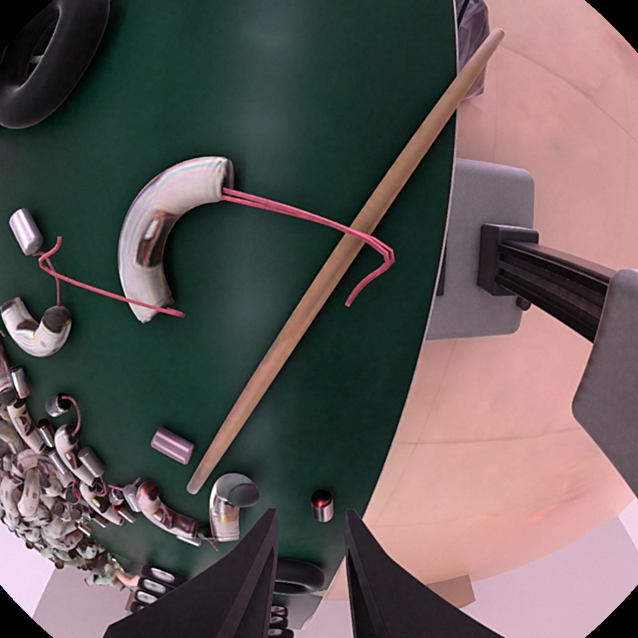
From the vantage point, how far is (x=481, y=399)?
101.6cm

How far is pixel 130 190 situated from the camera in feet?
0.246

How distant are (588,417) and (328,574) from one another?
0.291 m

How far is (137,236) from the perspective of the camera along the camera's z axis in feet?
0.223

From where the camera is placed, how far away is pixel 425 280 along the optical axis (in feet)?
0.282

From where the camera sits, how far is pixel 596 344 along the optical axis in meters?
0.180

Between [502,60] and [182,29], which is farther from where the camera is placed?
[502,60]

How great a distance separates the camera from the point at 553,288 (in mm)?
354

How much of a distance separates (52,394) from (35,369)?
0.059 feet

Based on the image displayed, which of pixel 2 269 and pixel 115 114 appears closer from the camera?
pixel 115 114

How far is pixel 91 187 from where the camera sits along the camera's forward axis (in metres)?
0.073

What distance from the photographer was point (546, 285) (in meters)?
0.371

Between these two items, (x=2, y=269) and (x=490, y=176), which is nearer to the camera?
(x=2, y=269)

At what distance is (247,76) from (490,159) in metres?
0.927

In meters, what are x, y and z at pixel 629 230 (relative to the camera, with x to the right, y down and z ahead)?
(1.414, -0.401, 0.697)

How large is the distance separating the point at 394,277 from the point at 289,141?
0.052m

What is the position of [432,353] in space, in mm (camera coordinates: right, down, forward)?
(394, 120, 935)
